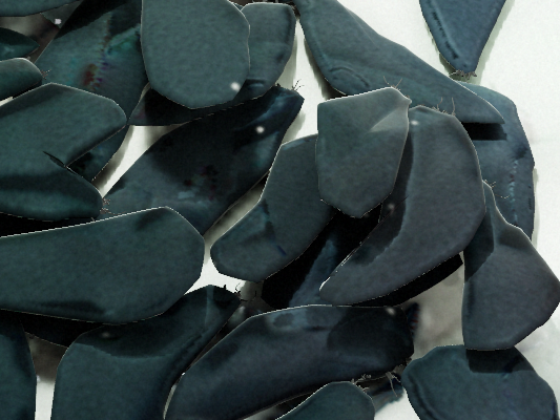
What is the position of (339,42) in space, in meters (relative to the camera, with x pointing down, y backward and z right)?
(-0.042, -0.499, 0.015)

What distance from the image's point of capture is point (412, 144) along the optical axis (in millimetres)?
462

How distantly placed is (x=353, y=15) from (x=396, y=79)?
0.097 feet

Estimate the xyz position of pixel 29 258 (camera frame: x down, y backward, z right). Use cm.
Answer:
(1.1, -43.7, -5.5)

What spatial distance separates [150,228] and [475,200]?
0.072m

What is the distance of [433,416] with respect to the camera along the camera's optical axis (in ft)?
1.376

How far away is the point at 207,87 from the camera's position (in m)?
0.453

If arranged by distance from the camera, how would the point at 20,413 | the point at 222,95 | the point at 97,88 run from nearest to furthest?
the point at 20,413 → the point at 222,95 → the point at 97,88

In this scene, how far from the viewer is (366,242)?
0.439 metres

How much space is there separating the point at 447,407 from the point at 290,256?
2.06 inches

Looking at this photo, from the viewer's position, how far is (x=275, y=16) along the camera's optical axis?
0.505m

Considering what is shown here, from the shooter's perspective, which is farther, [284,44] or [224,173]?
[284,44]

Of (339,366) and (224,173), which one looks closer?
(339,366)

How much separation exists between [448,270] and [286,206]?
40mm

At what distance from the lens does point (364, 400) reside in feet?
1.408

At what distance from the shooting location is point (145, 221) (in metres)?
0.443

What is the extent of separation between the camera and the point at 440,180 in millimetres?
451

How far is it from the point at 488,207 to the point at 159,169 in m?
0.077

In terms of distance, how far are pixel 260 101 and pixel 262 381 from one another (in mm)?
86

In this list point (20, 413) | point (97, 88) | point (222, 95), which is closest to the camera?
point (20, 413)

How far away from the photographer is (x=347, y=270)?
0.435 m

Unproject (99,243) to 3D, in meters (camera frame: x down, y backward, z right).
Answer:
(0.007, -0.439, -0.040)

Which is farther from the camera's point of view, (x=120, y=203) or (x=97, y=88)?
(x=97, y=88)
